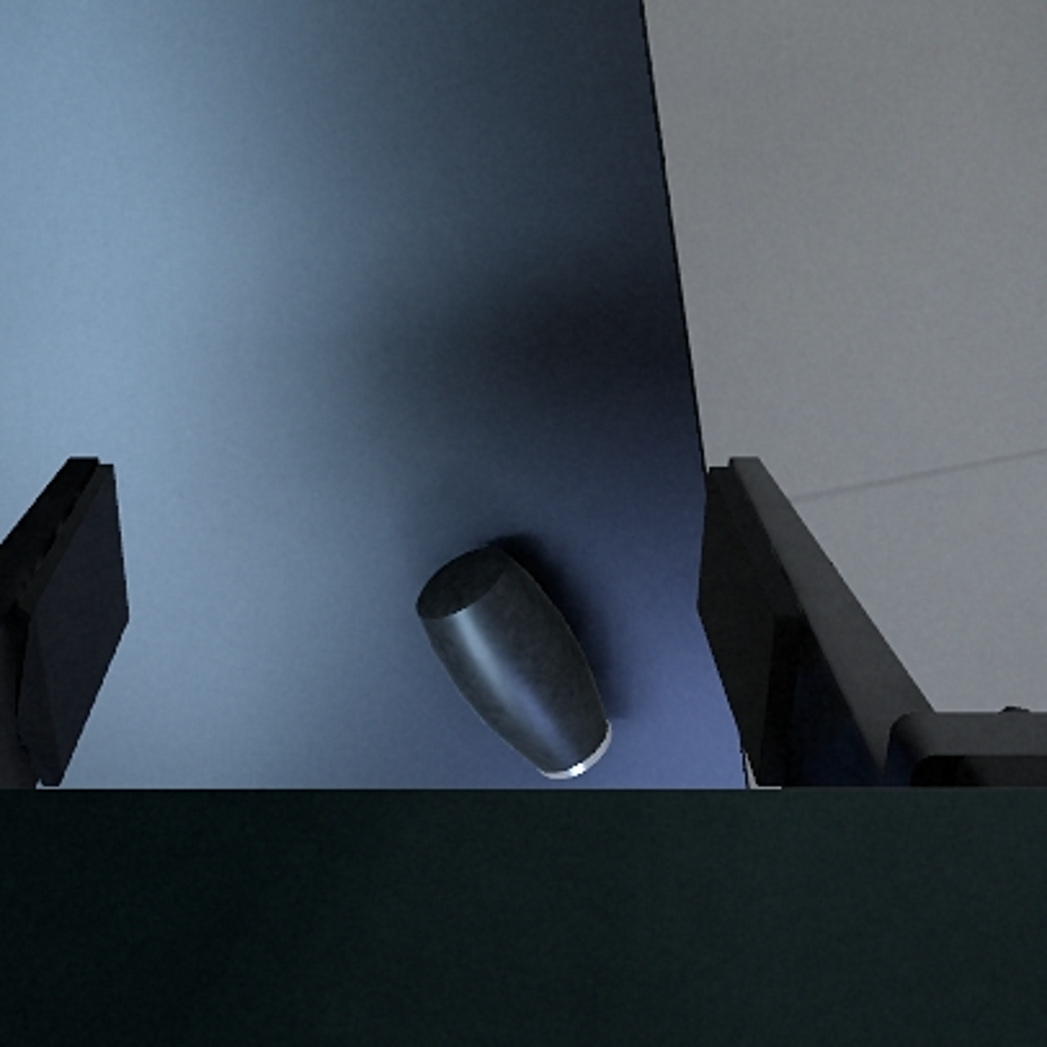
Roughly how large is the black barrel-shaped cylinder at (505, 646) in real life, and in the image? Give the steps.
Physical size: about 5.2 cm
Endpoints: (444, 565), (593, 763)
Size in the image = sqrt((593 - 444)^2 + (763 - 565)^2) = 248 px
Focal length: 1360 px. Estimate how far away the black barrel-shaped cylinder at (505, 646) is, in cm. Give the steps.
Depth = focal length * physical size / size in the image = 1360 * 5.2 / 248 = 28.5 cm
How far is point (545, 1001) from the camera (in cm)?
8.4
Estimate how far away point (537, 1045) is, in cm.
8.1
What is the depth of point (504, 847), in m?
0.097
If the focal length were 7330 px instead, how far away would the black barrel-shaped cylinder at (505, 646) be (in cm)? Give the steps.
Depth = focal length * physical size / size in the image = 7330 * 5.2 / 248 = 153.7 cm
